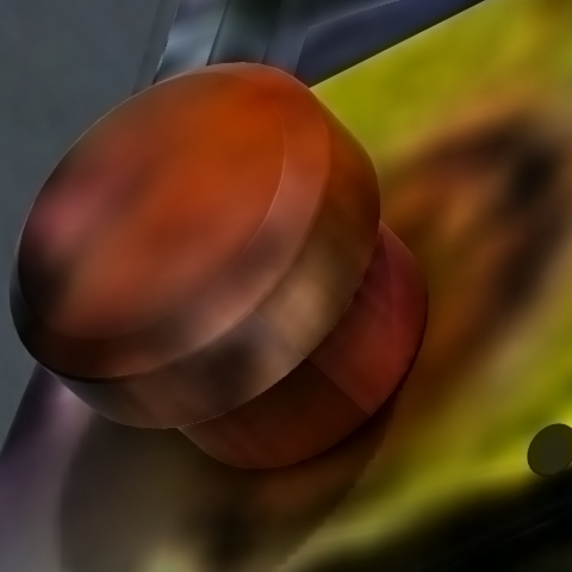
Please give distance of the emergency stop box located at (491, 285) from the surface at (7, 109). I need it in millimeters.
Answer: 648 mm.
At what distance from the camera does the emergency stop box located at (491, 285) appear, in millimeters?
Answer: 401 mm.
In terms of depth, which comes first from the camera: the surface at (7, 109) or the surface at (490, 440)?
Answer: The surface at (490, 440).
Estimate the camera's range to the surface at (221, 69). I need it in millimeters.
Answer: 400 mm.
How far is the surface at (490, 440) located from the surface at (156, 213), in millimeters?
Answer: 42 mm.
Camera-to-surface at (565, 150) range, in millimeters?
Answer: 405 mm.
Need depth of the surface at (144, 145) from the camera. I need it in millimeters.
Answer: 398 mm.
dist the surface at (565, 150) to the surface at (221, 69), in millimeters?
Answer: 39 mm.
